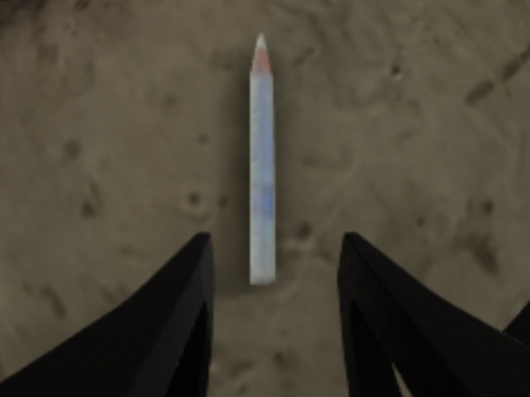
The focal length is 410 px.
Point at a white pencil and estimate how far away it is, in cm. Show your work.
Position in the image: (262, 189)
Edge pixels: (262, 32), (262, 284)
Span in pixels = 284 - 32 = 252 px
True span ≈ 8.2 cm
Depth = focal length · true span / span in pixels = 410 · 8.2 / 252 = 13.3 cm
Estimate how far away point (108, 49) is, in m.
0.139
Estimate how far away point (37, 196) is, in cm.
13.0
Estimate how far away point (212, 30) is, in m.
0.141
